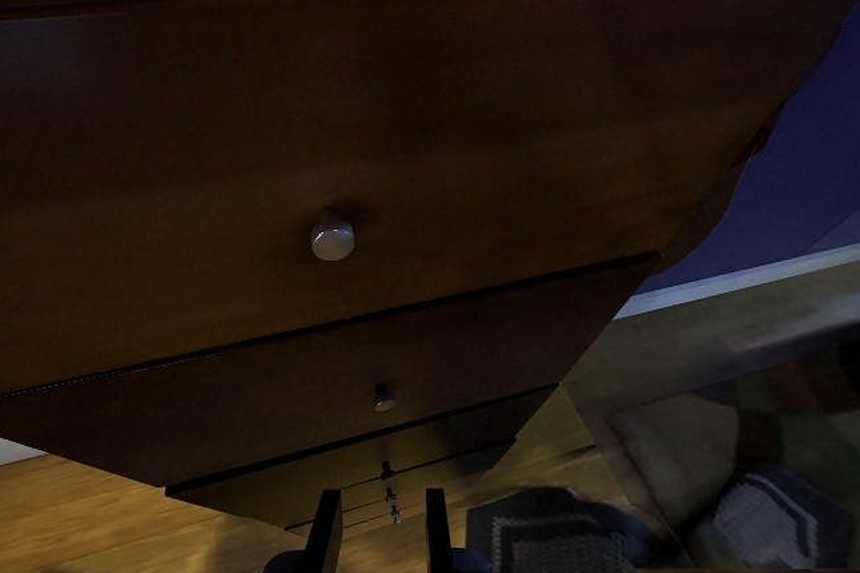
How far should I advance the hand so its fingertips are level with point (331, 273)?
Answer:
0.010 meters
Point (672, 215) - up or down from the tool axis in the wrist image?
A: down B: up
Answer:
B
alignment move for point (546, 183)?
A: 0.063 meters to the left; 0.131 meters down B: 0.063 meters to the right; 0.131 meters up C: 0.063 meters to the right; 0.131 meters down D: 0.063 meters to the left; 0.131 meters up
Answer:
B
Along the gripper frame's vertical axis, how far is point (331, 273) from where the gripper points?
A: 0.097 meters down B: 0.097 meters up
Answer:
B
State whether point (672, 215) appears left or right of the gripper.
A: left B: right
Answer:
B
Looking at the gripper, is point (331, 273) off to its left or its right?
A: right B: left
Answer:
B
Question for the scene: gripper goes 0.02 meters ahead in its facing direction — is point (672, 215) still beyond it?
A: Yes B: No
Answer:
A
